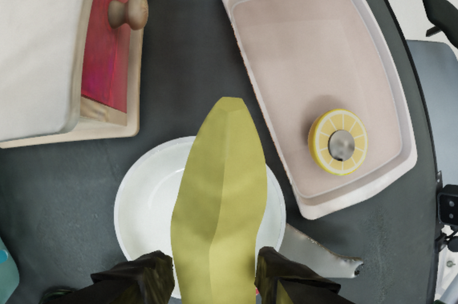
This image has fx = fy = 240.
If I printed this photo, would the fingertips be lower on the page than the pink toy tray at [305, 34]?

yes

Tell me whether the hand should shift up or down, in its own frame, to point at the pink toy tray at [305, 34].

up

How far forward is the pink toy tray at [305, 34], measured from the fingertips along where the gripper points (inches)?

4.7

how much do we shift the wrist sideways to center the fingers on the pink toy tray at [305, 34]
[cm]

6.7 to the right

